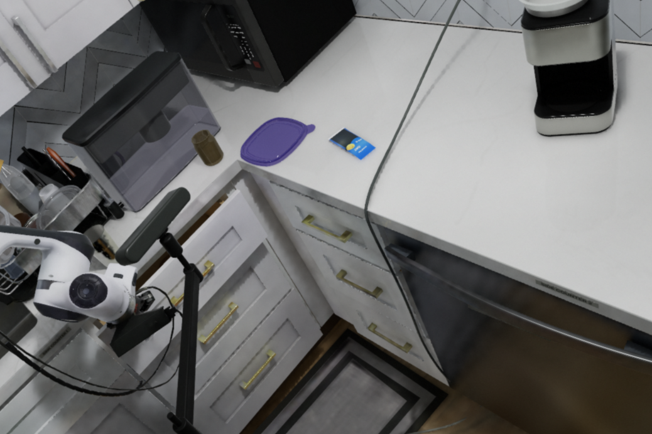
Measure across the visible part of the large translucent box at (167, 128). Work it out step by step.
Real span: about 36.6 cm
Opposite edges: (97, 180), (206, 101)
Span in the image = sqrt((206 - 97)^2 + (180 - 101)^2) = 135 px
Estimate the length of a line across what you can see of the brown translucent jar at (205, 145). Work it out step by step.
Real span: about 10.0 cm
Opposite edges: (197, 131), (216, 164)
Span in the image = sqrt((216 - 197)^2 + (164 - 131)^2) = 38 px
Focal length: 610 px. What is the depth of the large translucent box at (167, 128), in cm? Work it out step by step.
Depth = focal length * real span / span in the image = 610 * 36.6 / 135 = 165.4 cm
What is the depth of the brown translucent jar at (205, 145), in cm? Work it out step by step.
Depth = focal length * real span / span in the image = 610 * 10.0 / 38 = 160.5 cm
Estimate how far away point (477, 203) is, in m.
1.19
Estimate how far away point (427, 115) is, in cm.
142.5
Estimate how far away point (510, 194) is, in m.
1.17
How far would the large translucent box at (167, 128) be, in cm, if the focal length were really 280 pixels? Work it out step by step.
Depth = focal length * real span / span in the image = 280 * 36.6 / 135 = 75.9 cm
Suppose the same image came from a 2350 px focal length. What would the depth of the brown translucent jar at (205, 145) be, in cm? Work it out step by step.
Depth = focal length * real span / span in the image = 2350 * 10.0 / 38 = 618.4 cm
